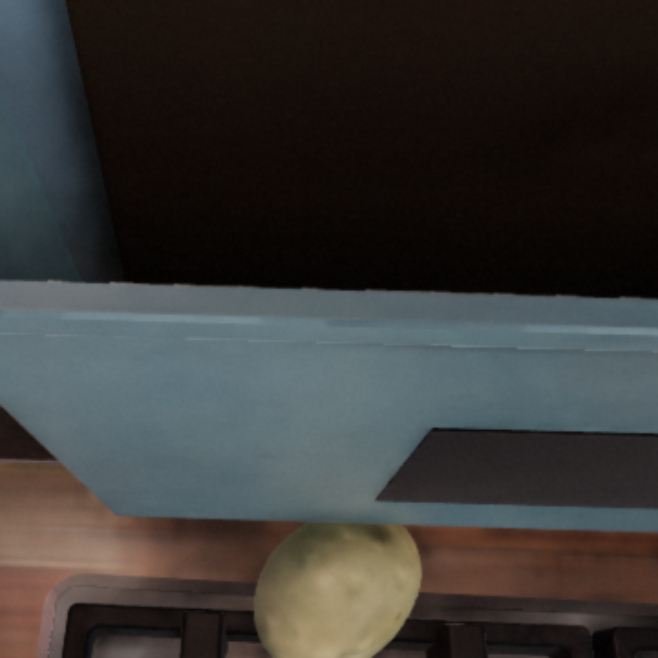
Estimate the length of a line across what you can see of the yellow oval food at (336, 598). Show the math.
Physical size ≈ 3.7 cm
Edge pixels: (254, 598), (416, 598)
Apparent size = 416 - 254 = 162 px
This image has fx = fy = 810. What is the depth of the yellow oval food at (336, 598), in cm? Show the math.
Depth = focal length × physical size / apparent size = 810 × 3.7 / 162 = 18.5 cm
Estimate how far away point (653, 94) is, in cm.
10.0
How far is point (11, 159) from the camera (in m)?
0.11
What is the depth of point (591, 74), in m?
0.10
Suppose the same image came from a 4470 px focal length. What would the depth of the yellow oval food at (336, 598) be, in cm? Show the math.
Depth = focal length × physical size / apparent size = 4470 × 3.7 / 162 = 102.1 cm
